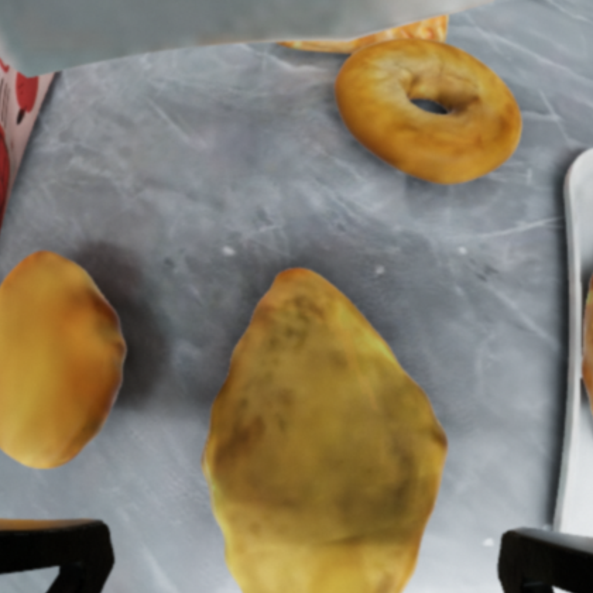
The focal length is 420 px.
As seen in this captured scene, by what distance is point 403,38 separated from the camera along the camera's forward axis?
19.1 cm

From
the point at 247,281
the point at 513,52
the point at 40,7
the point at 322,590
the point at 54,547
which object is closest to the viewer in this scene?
the point at 40,7

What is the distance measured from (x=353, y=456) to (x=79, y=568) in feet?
0.264

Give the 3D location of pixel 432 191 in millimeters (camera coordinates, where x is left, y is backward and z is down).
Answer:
(-65, -190, -51)

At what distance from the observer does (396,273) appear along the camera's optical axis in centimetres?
18.0

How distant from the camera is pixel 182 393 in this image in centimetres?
17.6

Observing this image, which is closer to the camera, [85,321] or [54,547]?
[54,547]

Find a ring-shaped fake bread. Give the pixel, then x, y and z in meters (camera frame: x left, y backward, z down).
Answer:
(472, 132), at (-0.079, -0.169, -0.075)

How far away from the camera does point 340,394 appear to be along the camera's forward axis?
12.9cm

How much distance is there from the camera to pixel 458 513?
14.6cm

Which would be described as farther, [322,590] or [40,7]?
[322,590]

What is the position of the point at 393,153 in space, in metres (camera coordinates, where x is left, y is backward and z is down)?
(-0.043, -0.177, -0.064)

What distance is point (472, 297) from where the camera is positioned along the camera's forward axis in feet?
0.566

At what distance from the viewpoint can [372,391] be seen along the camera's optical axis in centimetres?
12.8

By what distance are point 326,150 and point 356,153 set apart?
15 mm

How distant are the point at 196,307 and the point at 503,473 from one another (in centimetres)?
15.2

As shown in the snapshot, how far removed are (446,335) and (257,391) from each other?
0.085 metres

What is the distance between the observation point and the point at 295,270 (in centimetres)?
16.1

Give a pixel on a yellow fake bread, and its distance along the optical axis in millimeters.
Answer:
(314,442), 121 millimeters
